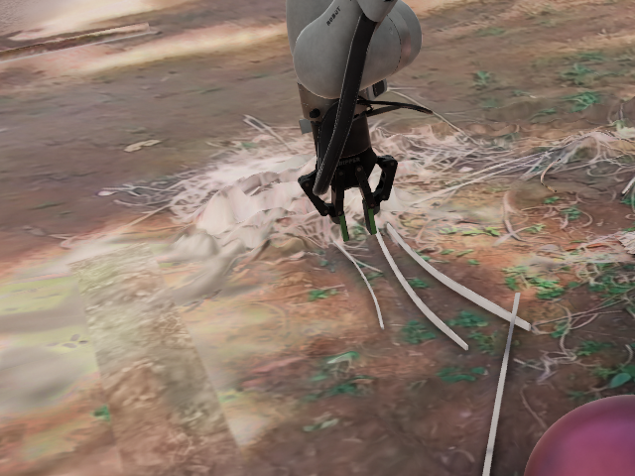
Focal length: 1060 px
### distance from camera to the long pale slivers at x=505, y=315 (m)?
1.35 m.

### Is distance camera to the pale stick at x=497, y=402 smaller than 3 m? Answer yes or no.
Yes.

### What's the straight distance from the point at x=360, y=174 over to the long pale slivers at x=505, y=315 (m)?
0.27 m.

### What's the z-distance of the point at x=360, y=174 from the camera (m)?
1.42 m.

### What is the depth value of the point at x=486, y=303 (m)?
1.38 m.

